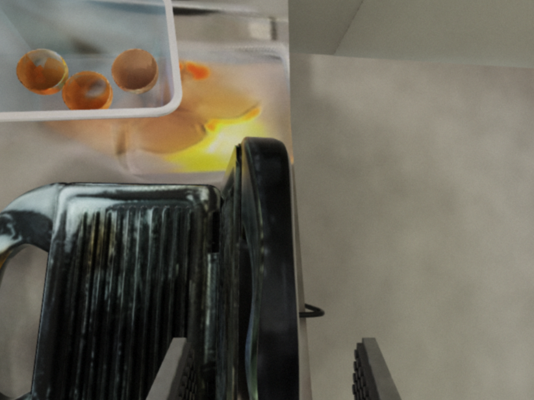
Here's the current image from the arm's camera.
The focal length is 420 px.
<question>how far is the spot at pixel (138, 114) in front of gripper along the direction its pointing</question>
<answer>8.5 inches.</answer>
<question>How far is the spot at pixel (23, 65) from me, looking through this camera?</question>
<answer>15.6 inches.</answer>
<question>Right or left: which way to slide the gripper toward the spot at pixel (23, 65)?</question>
<answer>Left.</answer>
<question>Give the lateral move that would center the gripper on the spot at pixel (138, 114).</question>
<answer>Left 4.4 inches.</answer>
